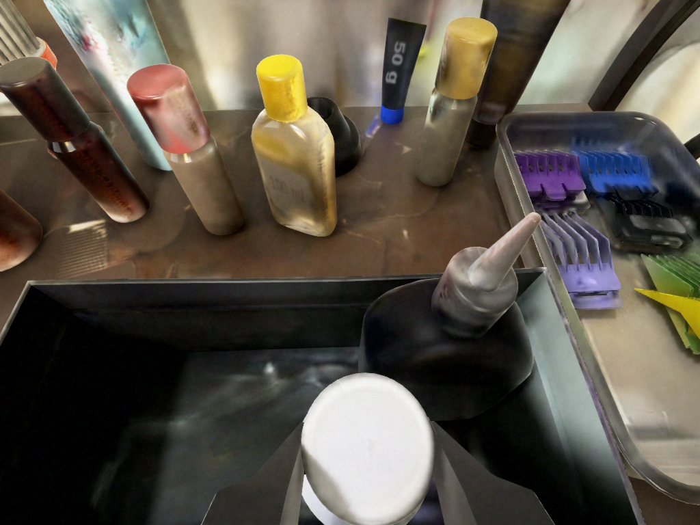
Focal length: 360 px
Give me the depth of the lavender guide comb at [590, 277].
(A) 0.112 m
(B) 0.227 m
=> (B) 0.227 m
Depth reading at the point at [502, 129]?
(A) 1.009 m
(B) 0.525 m
(C) 0.142 m
(D) 0.273 m
=> (D) 0.273 m
what depth is the yellow capped bottle at [306, 204] at
(A) 0.440 m
(B) 1.419 m
(C) 0.790 m
(D) 0.245 m
=> (D) 0.245 m
Depth reading at the dark capped bottle at [91, 169]?
(A) 0.048 m
(B) 0.140 m
(C) 0.082 m
(D) 0.239 m
=> (D) 0.239 m
How far off is the dark capped bottle at [91, 169] from the blue guide comb at [630, 163]?
(A) 0.401 m
(B) 0.170 m
(C) 0.261 m
=> (A) 0.401 m
Checking: how far is the lavender guide comb at [590, 277] from the yellow capped bottle at [306, 204]?
(A) 0.124 m
(B) 0.191 m
=> (B) 0.191 m
Estimate the distance from the camera to the blue guide comb at [630, 163].
(A) 0.168 m
(B) 0.287 m
=> (B) 0.287 m
Tell me the distance from the camera to the point at [107, 260].
(A) 0.267 m
(B) 0.534 m
(C) 0.378 m
=> (A) 0.267 m
